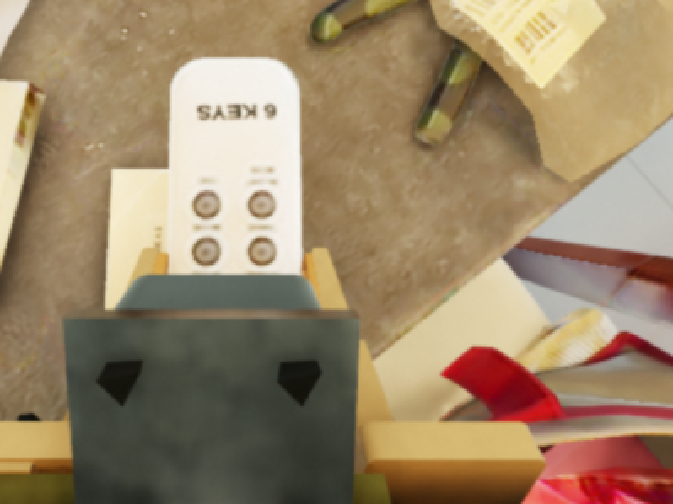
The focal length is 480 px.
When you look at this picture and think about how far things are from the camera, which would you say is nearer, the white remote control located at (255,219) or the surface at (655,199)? the white remote control located at (255,219)
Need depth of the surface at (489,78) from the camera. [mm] 251mm
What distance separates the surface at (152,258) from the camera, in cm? 12.2cm
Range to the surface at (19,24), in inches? 8.0in
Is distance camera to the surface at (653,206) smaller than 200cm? yes
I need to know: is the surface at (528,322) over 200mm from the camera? yes
